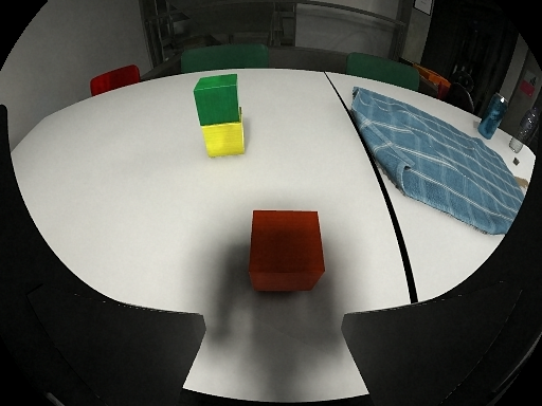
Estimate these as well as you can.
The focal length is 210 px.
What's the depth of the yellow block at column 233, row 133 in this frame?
25 centimetres
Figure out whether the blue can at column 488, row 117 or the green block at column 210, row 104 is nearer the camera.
the green block
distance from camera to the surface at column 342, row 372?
12 centimetres
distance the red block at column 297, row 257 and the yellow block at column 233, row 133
18 centimetres
